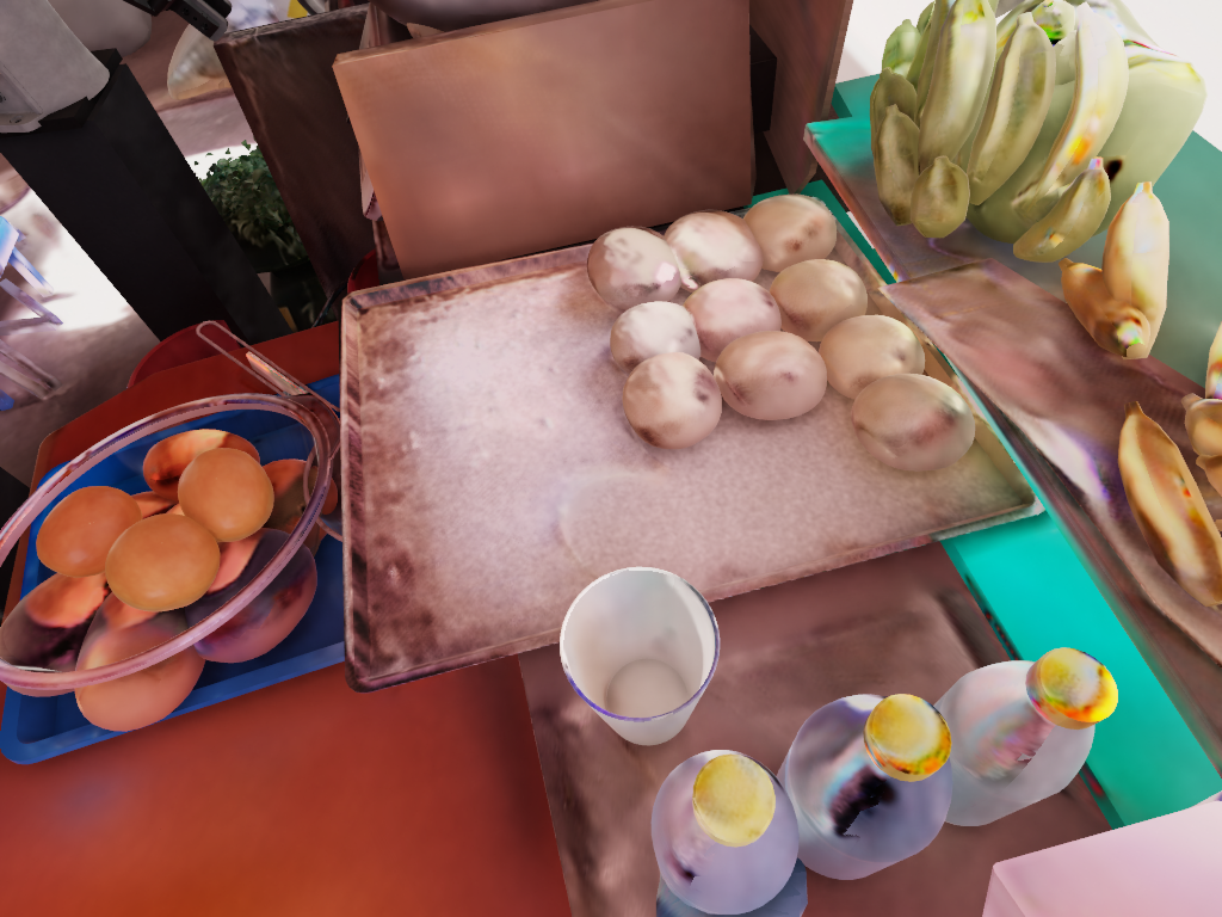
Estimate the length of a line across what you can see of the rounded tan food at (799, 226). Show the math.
Real size: about 6.7 cm
Edge pixels: (756, 240), (832, 217)
Size in the image = sqrt((832 - 756)^2 + (240 - 217)^2) = 79 px
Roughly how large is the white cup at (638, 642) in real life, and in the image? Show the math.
Real size: about 8.2 cm
Edge pixels: (584, 588), (697, 702)
Size in the image = sqrt((697 - 584)^2 + (702 - 588)^2) = 161 px
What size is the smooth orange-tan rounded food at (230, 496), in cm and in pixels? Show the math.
Real size: about 7.3 cm
Edge pixels: (191, 462), (263, 525)
Size in the image = sqrt((263 - 191)^2 + (525 - 462)^2) = 96 px
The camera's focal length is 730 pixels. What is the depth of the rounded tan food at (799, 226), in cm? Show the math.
Depth = focal length * real size / size in the image = 730 * 6.7 / 79 = 61.9 cm
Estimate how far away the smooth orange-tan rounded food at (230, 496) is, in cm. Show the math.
Depth = focal length * real size / size in the image = 730 * 7.3 / 96 = 55.5 cm
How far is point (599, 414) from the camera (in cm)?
55.2
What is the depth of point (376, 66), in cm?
56.2
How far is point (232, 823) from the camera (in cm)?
52.0
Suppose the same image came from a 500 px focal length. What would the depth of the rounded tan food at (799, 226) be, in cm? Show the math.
Depth = focal length * real size / size in the image = 500 * 6.7 / 79 = 42.4 cm
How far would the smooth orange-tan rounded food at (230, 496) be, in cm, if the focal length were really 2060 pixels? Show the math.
Depth = focal length * real size / size in the image = 2060 * 7.3 / 96 = 156.6 cm
